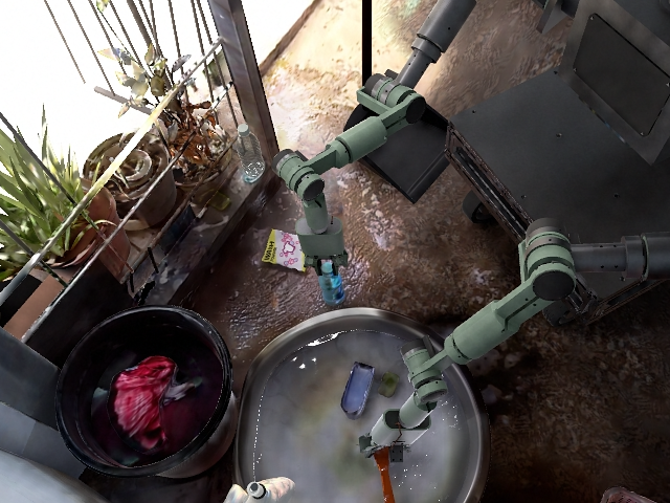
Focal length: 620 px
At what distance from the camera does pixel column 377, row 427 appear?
1.24 m

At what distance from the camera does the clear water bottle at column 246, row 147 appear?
1.58 m

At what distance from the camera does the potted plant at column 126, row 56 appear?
1.39 m

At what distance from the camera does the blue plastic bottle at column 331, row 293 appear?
1.54 m

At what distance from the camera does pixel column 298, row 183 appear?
1.18 m

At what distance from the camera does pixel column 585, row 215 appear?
1.26 m

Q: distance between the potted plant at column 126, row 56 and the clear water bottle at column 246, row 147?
0.35 m

